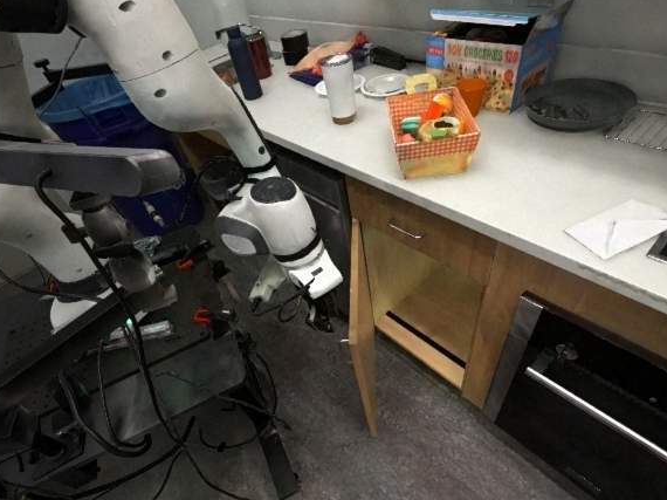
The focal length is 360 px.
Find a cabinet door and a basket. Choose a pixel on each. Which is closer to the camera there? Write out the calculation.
Cabinet door: at (357, 273), depth ≈ 93.3 cm
Basket: at (445, 157), depth ≈ 78.2 cm
Comparison: 78.2 < 93.3
Closer to the camera: basket
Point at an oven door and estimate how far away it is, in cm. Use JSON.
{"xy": [618, 463], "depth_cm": 82.6}
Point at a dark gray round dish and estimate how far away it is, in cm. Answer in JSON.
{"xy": [603, 104], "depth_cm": 91.5}
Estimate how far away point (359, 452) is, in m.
1.293
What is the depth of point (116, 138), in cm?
180.9
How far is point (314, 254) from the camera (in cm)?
61.5
